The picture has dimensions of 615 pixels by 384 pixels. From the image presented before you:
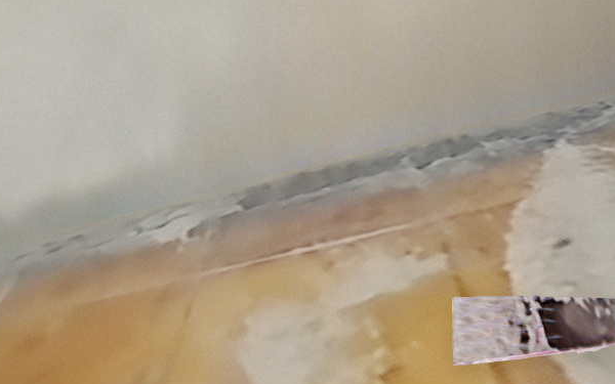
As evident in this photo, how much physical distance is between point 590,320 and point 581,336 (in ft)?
0.042

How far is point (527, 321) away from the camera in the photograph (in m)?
0.277

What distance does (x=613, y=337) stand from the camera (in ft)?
0.830

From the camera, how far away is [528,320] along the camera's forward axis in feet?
0.908

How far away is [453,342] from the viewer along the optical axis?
11.10 inches

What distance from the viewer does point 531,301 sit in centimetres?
28.7

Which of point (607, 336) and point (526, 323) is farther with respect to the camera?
point (526, 323)

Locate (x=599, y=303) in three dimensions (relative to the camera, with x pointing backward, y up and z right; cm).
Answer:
(-27.3, -6.1, 16.1)

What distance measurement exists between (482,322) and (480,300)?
17 mm

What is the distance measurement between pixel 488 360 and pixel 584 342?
4.9cm

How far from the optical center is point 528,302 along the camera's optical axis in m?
0.287

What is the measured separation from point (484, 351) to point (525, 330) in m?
0.026

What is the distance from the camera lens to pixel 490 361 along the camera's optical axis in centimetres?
26.4

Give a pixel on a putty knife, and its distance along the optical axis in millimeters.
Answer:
(577, 327), 265 millimeters

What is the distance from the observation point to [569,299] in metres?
0.281

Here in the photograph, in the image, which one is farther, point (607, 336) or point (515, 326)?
point (515, 326)

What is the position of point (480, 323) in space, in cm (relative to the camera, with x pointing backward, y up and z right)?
(-28.6, -7.5, 10.0)
